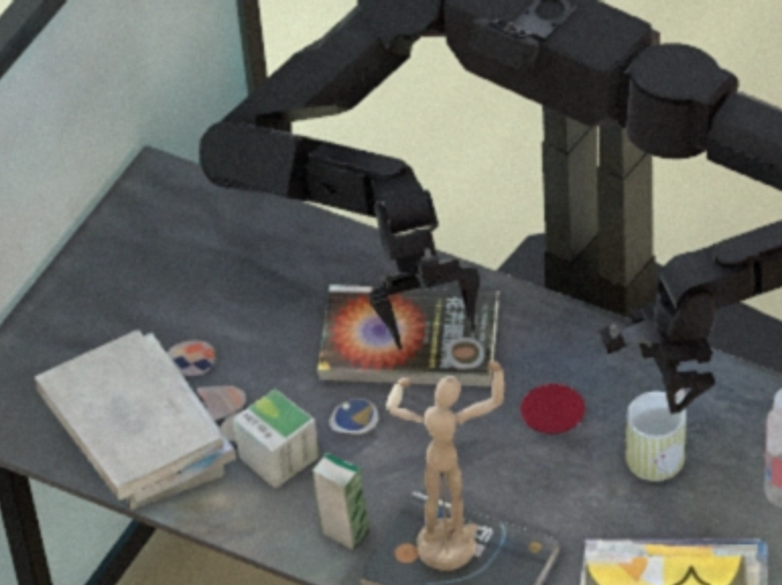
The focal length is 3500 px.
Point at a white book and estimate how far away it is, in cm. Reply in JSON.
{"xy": [137, 388], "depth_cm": 466.9}
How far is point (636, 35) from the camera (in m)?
4.603
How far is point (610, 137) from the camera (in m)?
4.864
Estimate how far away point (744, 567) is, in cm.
442.4
